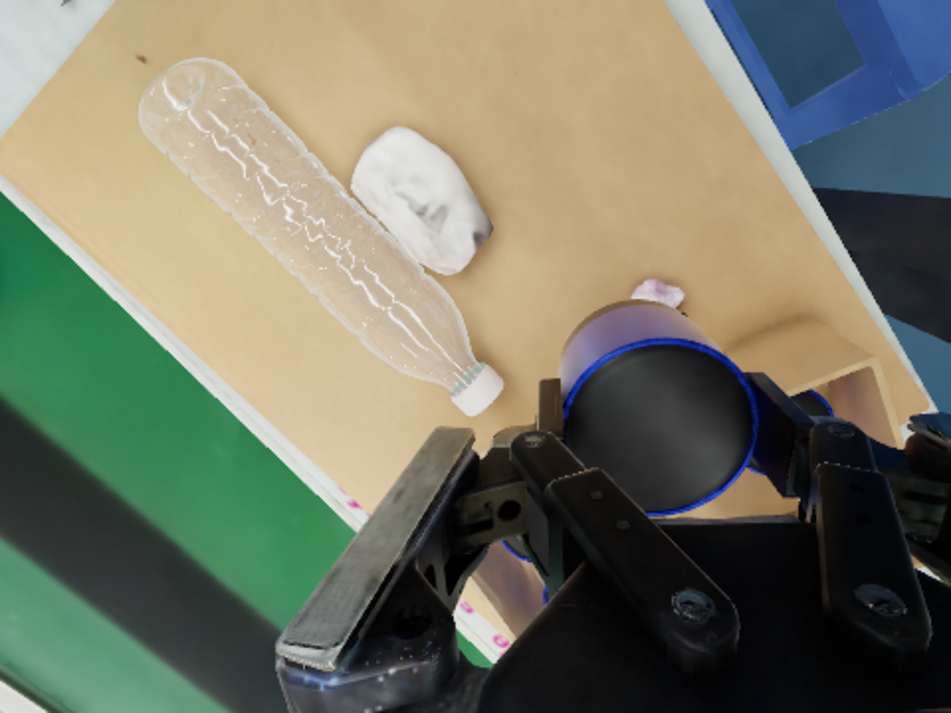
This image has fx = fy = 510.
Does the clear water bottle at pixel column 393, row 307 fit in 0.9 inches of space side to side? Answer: No
